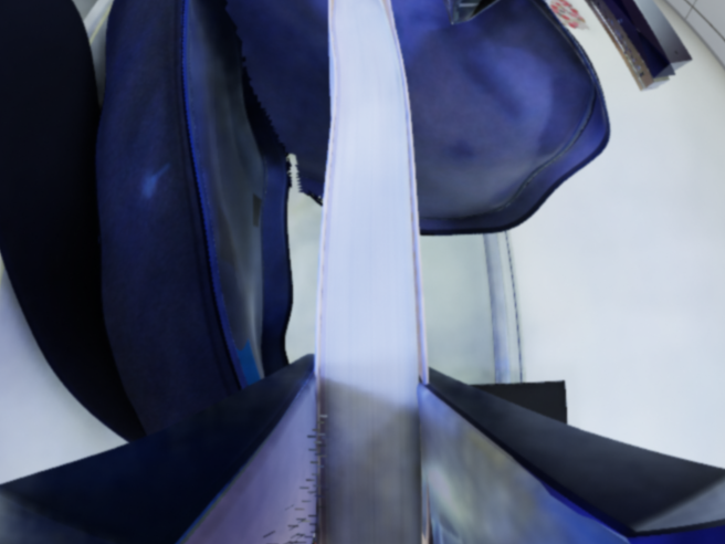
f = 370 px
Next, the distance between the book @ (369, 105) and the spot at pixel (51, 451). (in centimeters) It's about 18 cm.
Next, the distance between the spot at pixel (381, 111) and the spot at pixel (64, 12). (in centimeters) It's about 15 cm.
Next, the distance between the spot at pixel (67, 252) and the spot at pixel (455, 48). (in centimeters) It's about 22 cm.
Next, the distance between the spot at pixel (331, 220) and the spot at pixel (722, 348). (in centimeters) It's about 102 cm.
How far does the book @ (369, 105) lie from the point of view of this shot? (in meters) Around 0.08 m.
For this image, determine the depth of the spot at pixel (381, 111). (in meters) The spot at pixel (381, 111) sits about 0.08 m away.
